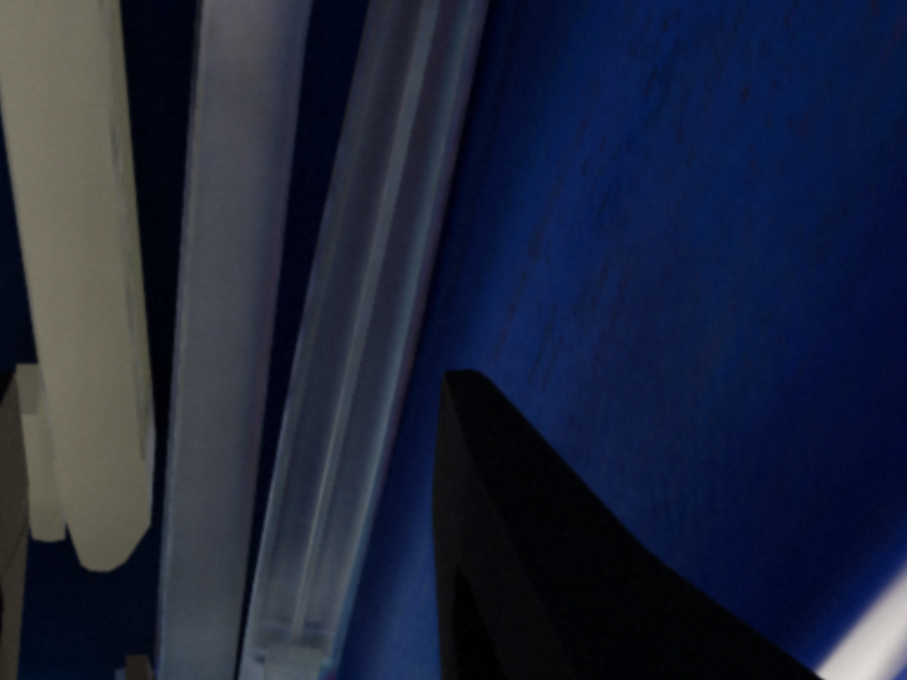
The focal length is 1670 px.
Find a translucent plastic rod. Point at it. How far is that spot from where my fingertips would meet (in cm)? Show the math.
Where the fingertips would meet: pixel (229, 431), depth ≈ 13.0 cm
Translucent plastic rod: pixel (404, 140), depth ≈ 19.2 cm
Ahead = object depth - fingertip depth = 19.2 - 13.0 = 6.2 cm
Right of the fingertips ≈ 1.9 cm
Down from the fingertips ≈ -2.9 cm
Straight-line distance = sqrt(ahead^2 + right^2 + down^2) = sqrt(6.2^2 + 1.9^2 + (-2.9)^2) = 7.1 cm
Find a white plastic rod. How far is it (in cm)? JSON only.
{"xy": [66, 91], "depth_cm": 18.3}
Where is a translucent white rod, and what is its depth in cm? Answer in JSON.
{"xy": [242, 22], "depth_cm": 17.6}
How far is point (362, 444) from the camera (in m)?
0.24
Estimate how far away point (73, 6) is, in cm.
17.3
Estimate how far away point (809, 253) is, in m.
0.13
